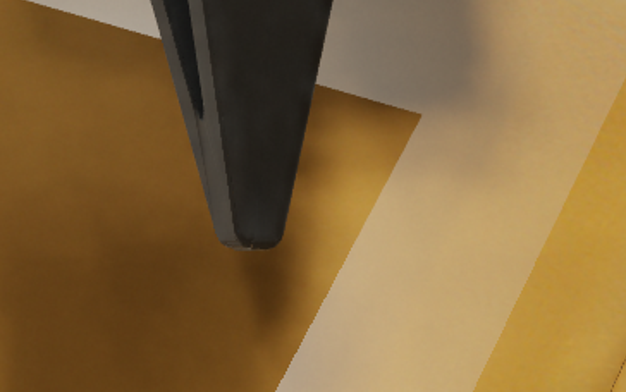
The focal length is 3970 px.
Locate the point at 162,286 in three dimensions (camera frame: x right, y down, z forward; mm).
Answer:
(-19, 11, 495)

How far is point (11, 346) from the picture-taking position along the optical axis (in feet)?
1.60

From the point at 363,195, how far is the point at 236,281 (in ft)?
0.07

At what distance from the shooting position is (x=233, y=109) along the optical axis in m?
0.44

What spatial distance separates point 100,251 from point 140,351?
18 millimetres

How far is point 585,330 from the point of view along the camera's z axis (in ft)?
1.61

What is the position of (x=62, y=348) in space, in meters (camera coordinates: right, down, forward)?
(-0.031, 0.019, 0.487)

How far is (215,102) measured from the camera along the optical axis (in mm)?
438

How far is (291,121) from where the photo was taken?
439mm

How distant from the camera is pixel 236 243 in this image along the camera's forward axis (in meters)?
0.45

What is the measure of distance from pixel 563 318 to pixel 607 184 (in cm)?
2.4

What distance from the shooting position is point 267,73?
0.44 metres

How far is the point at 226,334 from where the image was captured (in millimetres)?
489

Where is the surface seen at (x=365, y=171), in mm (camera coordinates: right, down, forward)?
(7, -3, 509)

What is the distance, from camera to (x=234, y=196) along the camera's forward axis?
441 millimetres
